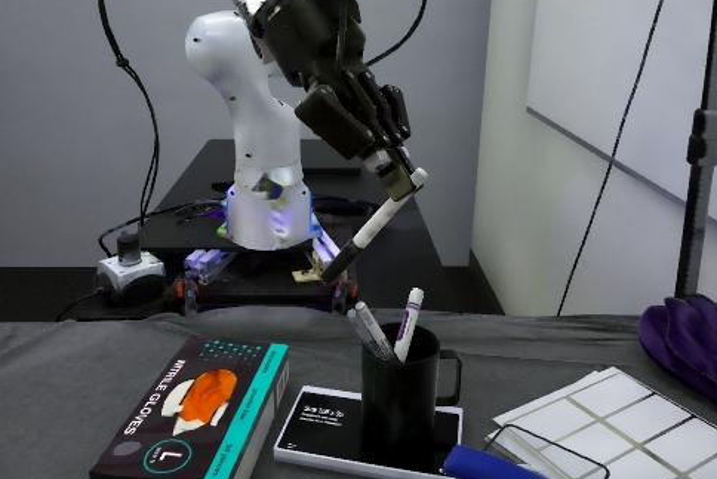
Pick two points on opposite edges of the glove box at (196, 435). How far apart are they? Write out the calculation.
Physical size ≈ 14.0 cm
Endpoints: (133, 410), (257, 460)
Apparent size = √((257 − 133)² + (460 − 410)²) = 134 px
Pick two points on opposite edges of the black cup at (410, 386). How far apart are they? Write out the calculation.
Physical size ≈ 11.1 cm
Endpoints: (361, 386), (460, 386)
Apparent size = 460 − 361 = 99 px
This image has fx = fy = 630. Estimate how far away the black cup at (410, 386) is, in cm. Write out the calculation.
Depth = focal length × physical size / apparent size = 630 × 11.1 / 99 = 70.6 cm
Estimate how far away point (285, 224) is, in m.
1.064
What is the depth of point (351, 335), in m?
0.906
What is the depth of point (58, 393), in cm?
77.9
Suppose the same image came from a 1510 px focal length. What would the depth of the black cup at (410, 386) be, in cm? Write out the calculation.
Depth = focal length × physical size / apparent size = 1510 × 11.1 / 99 = 169.3 cm
